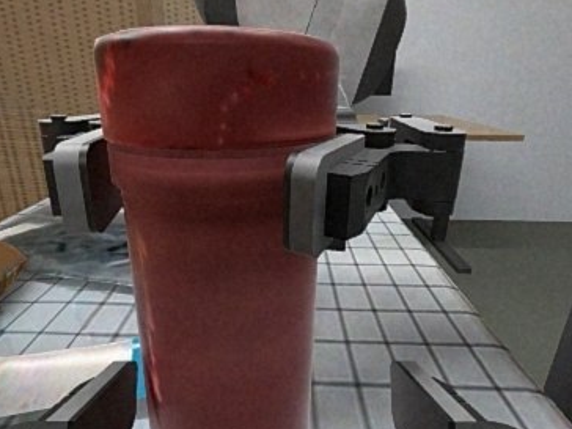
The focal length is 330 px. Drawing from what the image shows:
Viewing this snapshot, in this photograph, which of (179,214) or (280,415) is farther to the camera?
(280,415)

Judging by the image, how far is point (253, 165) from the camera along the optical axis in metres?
0.067

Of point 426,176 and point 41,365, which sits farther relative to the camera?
point 41,365

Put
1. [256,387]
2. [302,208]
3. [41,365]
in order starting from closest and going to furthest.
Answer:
[302,208]
[256,387]
[41,365]

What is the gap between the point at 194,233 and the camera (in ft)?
0.239

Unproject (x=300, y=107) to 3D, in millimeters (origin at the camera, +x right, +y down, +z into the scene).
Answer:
(3, -23, 68)

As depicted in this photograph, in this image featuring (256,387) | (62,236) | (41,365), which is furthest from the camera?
(62,236)

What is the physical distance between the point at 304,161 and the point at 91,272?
421 mm

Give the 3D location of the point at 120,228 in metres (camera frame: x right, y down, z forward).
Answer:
(-0.247, 0.017, 0.482)

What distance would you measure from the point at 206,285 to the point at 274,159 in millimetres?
33

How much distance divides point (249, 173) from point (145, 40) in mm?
32

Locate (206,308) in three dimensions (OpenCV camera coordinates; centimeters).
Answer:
(-1.9, 2.1, 8.0)

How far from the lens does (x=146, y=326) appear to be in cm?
8.9

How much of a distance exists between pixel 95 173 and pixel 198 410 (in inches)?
2.62

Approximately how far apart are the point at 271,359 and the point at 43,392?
25.2 cm

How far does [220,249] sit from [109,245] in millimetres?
424

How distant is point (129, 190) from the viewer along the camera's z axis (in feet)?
0.237

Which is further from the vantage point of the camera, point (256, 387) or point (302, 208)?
point (256, 387)

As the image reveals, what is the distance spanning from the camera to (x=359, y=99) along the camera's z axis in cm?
27.5

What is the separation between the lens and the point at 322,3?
23.3 centimetres

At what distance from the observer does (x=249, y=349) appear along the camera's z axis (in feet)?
0.282

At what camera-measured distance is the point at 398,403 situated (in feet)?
0.373

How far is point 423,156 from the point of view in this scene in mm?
92
